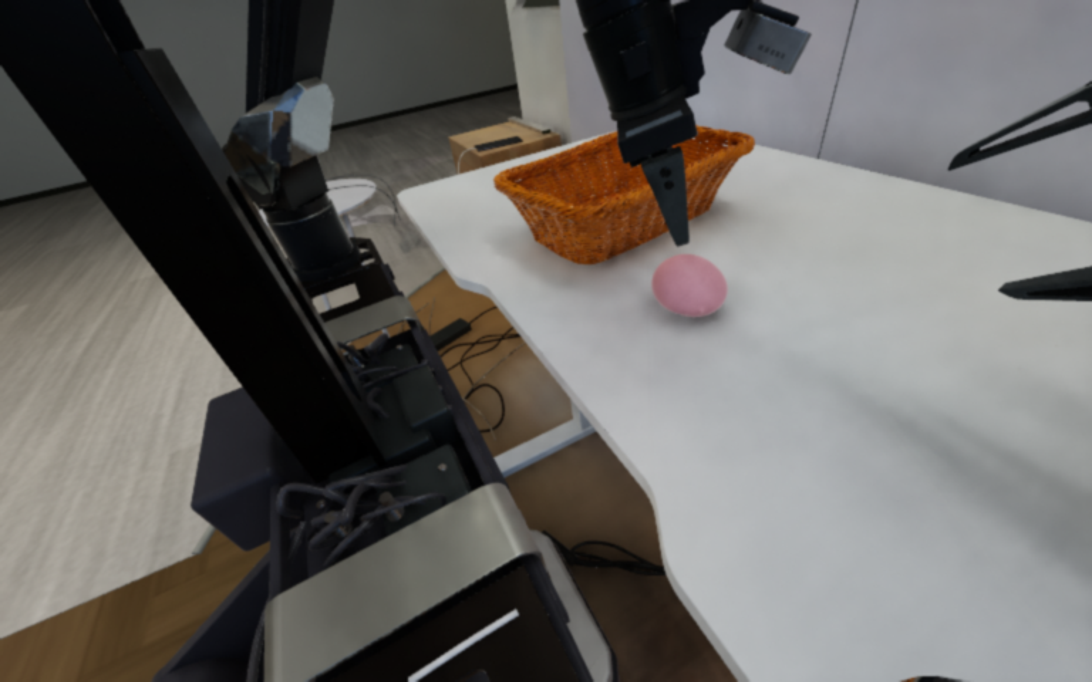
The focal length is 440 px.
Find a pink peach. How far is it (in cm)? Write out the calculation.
Position in the image: (688, 284)
Endpoints: (651, 285), (727, 285)
Span in pixels = 727 - 651 = 76 px
Physical span ≈ 6.7 cm
Depth = focal length × physical span / span in pixels = 440 × 6.7 / 76 = 38.8 cm
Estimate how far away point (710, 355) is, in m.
0.372
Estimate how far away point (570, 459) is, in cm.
120.9
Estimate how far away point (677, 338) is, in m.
0.395
